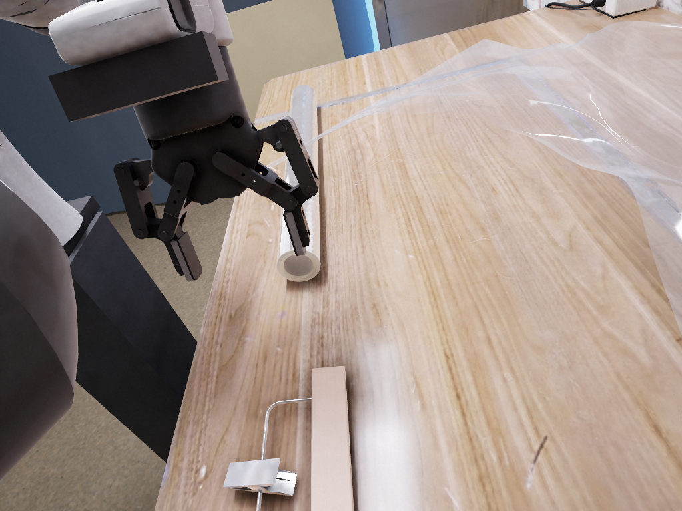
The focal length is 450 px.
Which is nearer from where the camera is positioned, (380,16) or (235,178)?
(235,178)

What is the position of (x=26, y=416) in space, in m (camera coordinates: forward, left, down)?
(0.090, 0.062, 0.032)

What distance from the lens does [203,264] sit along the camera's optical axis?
6.688ft

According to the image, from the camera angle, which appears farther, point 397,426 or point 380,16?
point 380,16

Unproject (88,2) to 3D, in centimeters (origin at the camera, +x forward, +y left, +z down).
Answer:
(27.0, 15.0, -15.1)

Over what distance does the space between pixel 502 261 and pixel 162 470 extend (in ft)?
4.22

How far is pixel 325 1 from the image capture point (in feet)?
6.23

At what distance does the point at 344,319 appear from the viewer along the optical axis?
42.8 cm

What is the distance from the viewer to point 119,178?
0.34 m

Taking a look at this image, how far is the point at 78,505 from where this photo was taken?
4.309 ft

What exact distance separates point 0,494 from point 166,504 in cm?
151.6

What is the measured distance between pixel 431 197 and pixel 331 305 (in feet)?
0.62

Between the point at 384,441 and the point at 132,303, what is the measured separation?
56.2 centimetres

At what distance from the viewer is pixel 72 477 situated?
138.7 centimetres

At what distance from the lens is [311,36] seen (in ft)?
6.51

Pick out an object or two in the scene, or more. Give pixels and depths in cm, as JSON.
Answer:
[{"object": "clear plastic sheet", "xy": [603, 115], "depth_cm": 45.0}, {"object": "wooden trouser hanger", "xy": [324, 424], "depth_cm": 33.6}]

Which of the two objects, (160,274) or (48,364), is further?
(160,274)

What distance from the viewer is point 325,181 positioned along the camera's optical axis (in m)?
0.62
